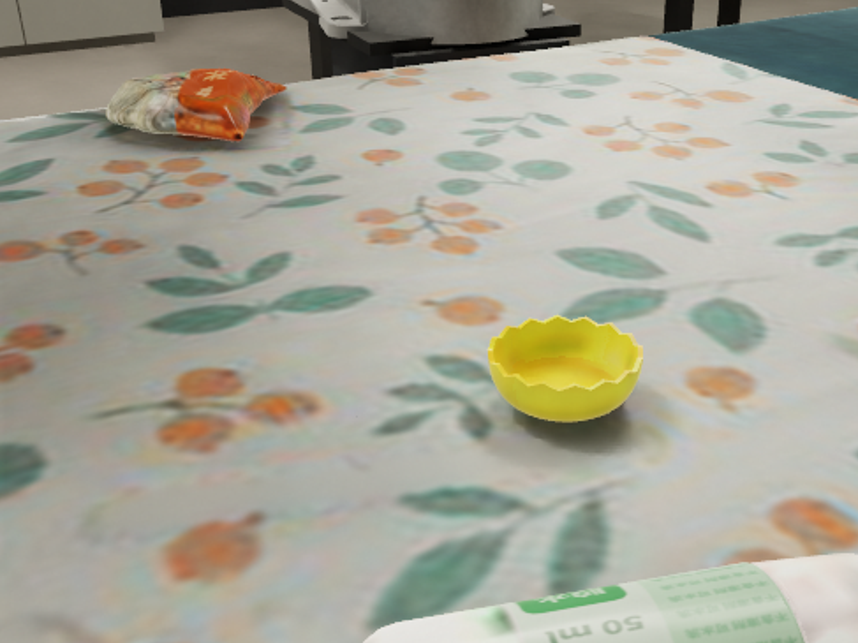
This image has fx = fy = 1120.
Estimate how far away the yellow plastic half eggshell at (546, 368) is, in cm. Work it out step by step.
Physical size ≈ 4.5 cm
Edges: (490, 368), (641, 368)
Apparent size = 641 - 490 = 151 px
Depth = focal length * physical size / apparent size = 1120 * 4.5 / 151 = 33.4 cm
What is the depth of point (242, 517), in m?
0.30
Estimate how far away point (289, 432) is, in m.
0.34
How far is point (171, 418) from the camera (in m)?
0.34
